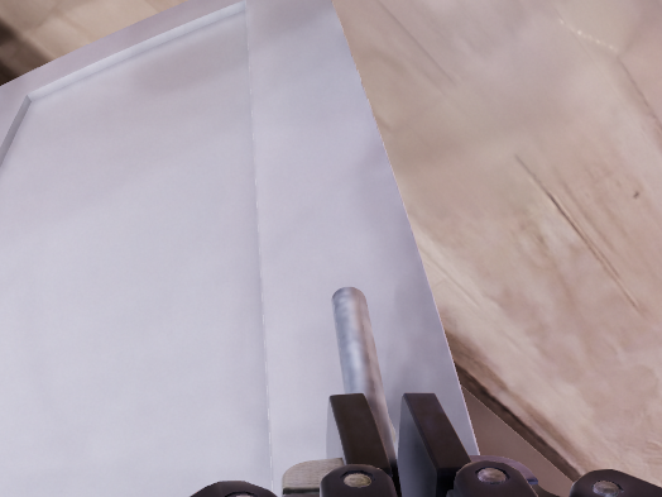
<question>Could you check which is nearer to the camera, the spot at x=600, y=396 or the spot at x=100, y=294? Tell me briefly.</question>
<answer>Closer: the spot at x=100, y=294</answer>
<question>If I'm looking through this camera, how far away is the spot at x=229, y=482? Tell me briefly.</question>
<answer>4.7 in, roughly.</answer>
<question>As seen in the photo, which lies farther from the camera: the spot at x=120, y=235 or the spot at x=322, y=202? Tell me briefly.</question>
<answer>The spot at x=120, y=235 is deeper.</answer>
